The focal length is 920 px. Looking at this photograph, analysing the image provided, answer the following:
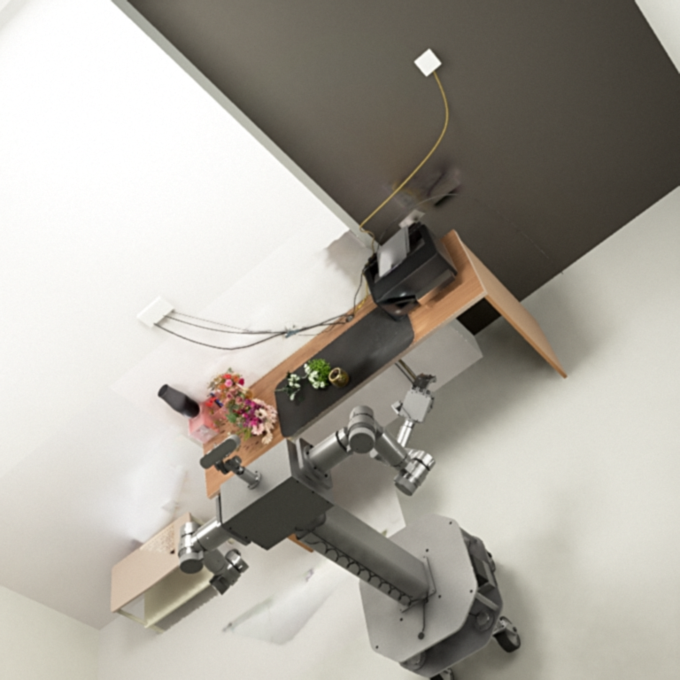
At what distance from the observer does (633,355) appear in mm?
4058

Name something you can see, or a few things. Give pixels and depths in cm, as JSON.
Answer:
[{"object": "dark vase", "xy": [189, 408], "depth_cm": 447.4}, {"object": "black box", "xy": [416, 273], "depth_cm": 390.1}]

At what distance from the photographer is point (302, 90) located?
382.3 cm

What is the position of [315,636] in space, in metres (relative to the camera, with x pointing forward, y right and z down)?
(4.382, -0.116, 1.412)

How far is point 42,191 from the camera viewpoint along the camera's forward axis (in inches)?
146.91

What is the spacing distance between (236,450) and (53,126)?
167.1 centimetres

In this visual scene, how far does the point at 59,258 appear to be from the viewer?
12.917 feet

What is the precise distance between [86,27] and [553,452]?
2.580m

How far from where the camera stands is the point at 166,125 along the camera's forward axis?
363.8cm

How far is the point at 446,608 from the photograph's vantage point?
11.338 ft

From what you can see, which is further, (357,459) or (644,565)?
(357,459)

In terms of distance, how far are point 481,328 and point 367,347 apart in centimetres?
93.6

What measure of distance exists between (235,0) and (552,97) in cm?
144.4

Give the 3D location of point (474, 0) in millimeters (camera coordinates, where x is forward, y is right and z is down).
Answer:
(3708, 541, -1370)

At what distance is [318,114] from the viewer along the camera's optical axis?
390.1 cm

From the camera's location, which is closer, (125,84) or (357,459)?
(125,84)

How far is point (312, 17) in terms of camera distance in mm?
3641
